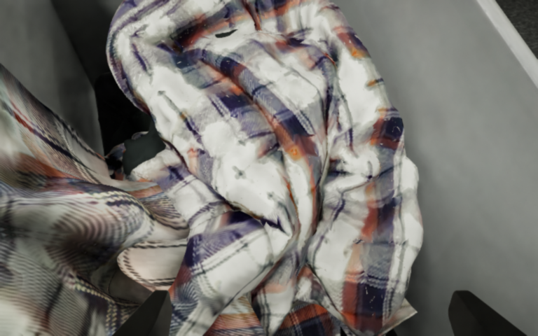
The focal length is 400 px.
What left-right shift would put the TCP in line with the point at <12, 102>, in cm? Format: JSON Positive means right.
Answer:
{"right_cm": -18}
What left-right shift would put the TCP in line with the point at <343, 221>, in cm? Format: JSON Count right as positive.
Answer:
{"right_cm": 6}
What left-right shift would put the TCP in line with the point at <528, 227>, in cm? Format: JSON Count right as positive.
Answer:
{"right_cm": 19}
Approach-axis distance from fingertips to the point at <343, 221>, please. In cm, please. Format: JSON
Answer:
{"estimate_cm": 24}
how far do the fingers have to go forward to get to the point at <528, 227>
In cm, please. Format: JSON
Answer:
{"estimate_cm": 17}
Still short of the point at <12, 102> after the jaws advance 30 cm straight ahead? Format: JSON
Answer:
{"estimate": false}
